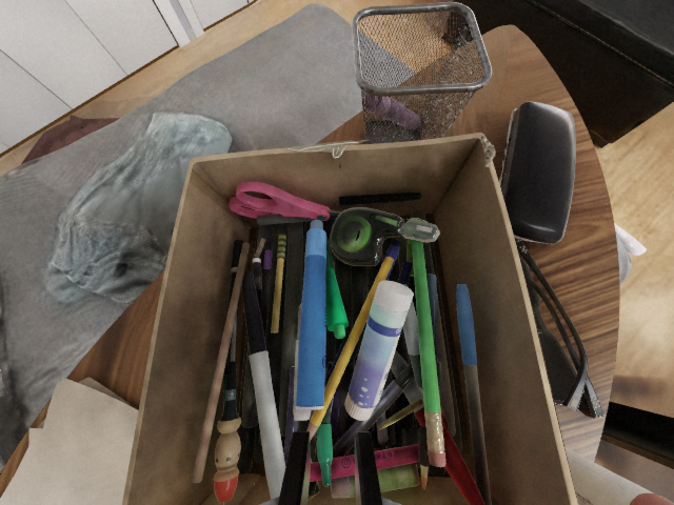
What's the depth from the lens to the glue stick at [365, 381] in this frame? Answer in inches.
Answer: 6.2 inches
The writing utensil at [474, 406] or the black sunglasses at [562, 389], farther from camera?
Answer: the black sunglasses
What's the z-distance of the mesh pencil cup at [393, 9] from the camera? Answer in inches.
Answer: 8.2 inches
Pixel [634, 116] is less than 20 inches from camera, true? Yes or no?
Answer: no
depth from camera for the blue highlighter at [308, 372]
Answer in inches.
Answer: 5.9 inches
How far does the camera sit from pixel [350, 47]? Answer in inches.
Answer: 38.9 inches
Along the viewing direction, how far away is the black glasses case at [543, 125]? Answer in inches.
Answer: 9.9 inches
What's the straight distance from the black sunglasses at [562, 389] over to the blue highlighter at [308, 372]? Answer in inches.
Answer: 8.5 inches
